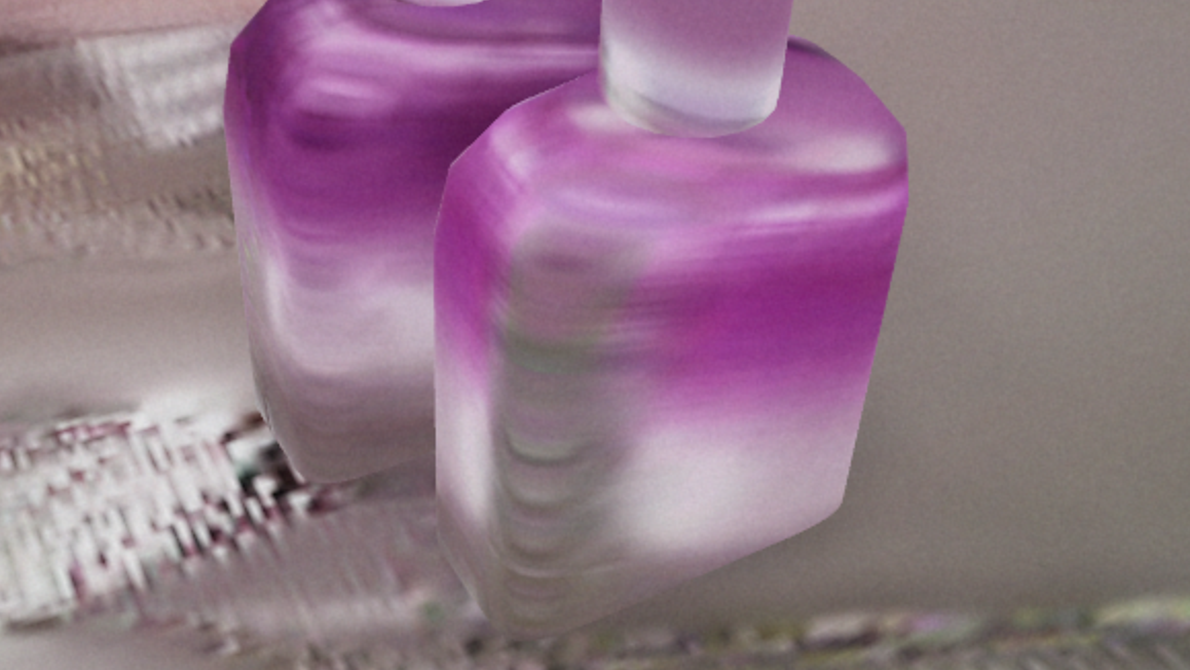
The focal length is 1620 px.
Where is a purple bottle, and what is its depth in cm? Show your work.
Pixel: (586, 383)
Endpoints: (436, 227), (901, 227)
Size in pixels = 901 - 436 = 465 px
Real size: about 6.0 cm
Distance = focal length * real size / size in pixels = 1620 * 6.0 / 465 = 20.9 cm
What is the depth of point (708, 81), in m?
0.182
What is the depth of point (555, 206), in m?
0.184
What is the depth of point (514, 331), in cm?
19.0
